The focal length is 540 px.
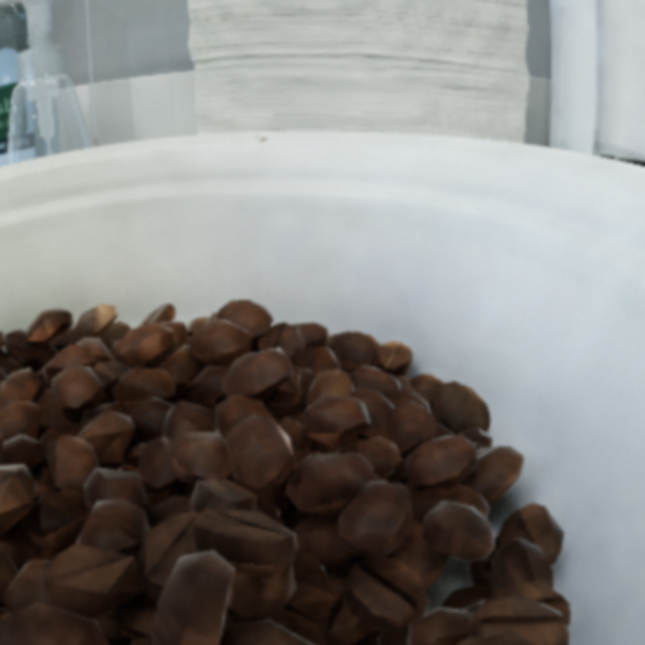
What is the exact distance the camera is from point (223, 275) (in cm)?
12.0

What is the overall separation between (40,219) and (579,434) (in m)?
0.112

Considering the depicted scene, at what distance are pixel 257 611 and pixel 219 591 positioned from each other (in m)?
0.012

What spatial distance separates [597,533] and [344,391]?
0.043 m

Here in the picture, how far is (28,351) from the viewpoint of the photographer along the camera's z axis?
0.304 ft

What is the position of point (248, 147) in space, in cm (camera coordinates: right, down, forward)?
(-1.7, -4.1, 11.9)

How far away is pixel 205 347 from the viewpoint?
3.17 inches

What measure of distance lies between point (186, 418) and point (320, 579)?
0.027 metres

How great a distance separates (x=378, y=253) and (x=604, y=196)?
1.91 inches

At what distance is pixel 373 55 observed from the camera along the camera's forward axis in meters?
0.327

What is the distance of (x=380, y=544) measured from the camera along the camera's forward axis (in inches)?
1.99

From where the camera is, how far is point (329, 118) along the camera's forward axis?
0.344 metres

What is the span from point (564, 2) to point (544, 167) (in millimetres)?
340

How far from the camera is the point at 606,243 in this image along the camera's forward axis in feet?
0.232

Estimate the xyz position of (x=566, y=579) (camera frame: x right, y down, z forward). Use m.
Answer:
(0.029, 0.030, 0.054)

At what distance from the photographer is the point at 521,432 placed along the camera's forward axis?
7.9cm

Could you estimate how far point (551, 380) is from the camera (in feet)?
0.249

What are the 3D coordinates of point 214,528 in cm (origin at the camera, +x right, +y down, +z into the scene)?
(-1.0, 1.8, 4.5)
